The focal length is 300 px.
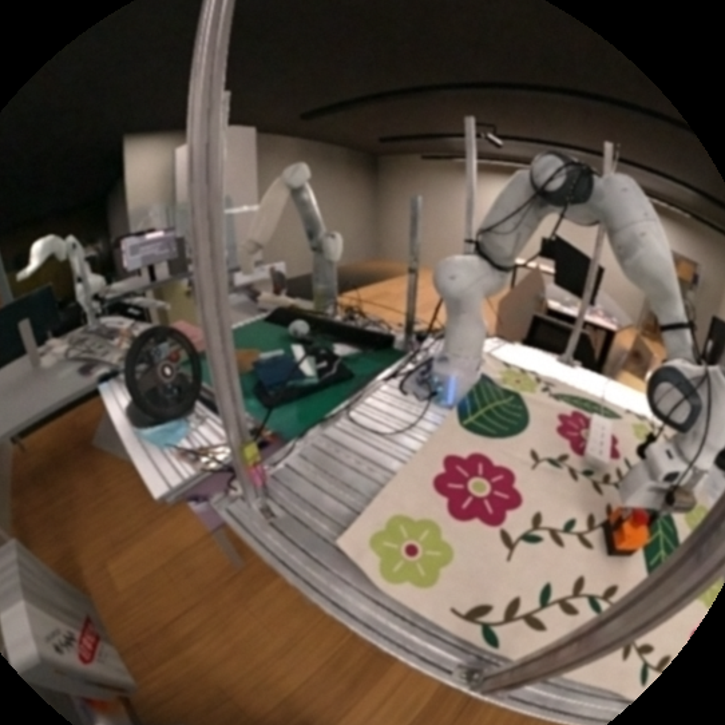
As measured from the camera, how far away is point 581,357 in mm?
1262

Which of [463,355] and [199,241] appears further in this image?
[463,355]

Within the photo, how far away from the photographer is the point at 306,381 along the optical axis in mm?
921

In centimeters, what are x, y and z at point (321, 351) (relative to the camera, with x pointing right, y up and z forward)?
(-15.6, 4.4, 113.9)

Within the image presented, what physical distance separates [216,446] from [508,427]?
768 mm

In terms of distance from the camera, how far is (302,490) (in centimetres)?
52.9

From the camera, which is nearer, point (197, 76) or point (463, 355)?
point (197, 76)

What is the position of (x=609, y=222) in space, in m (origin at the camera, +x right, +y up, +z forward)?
(0.404, 0.233, 0.335)

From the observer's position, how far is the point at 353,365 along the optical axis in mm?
1087

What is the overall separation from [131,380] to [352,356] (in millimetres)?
785

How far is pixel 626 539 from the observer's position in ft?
1.037

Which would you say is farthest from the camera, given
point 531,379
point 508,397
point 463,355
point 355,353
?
point 355,353

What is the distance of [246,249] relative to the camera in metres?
1.038

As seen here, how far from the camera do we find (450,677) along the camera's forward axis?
22.5 centimetres

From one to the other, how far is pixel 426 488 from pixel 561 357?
90.1cm

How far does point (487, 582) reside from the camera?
35.7cm
